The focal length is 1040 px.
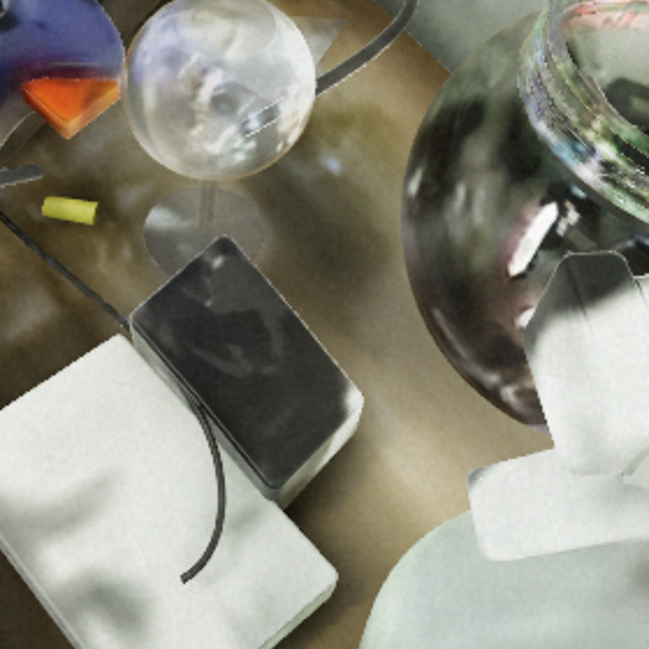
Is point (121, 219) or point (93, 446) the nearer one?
point (93, 446)

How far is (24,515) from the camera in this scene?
1.130 feet

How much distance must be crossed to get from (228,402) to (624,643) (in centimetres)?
17.0

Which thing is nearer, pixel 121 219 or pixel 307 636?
pixel 307 636

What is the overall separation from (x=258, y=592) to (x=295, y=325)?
0.322 ft

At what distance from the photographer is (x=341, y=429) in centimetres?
37.7

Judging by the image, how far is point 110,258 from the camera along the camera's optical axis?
0.432 m

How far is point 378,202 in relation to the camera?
0.469 meters

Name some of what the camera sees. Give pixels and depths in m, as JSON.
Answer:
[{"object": "clear sphere", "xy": [237, 119], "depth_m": 0.340}, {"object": "black adapter", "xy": [246, 406], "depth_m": 0.359}]

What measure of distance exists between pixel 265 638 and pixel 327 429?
0.073 metres

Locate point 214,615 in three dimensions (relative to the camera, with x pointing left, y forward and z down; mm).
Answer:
(36, 337, 93)

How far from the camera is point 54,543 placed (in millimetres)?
341

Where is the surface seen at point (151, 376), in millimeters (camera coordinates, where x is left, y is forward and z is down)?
(63, 379, 19)

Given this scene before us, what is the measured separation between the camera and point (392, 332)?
1.421 feet

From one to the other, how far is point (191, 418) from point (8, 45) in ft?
0.541

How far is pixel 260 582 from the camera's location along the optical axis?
13.59 inches

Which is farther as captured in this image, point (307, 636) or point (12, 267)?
point (12, 267)

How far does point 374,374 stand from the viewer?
421 millimetres
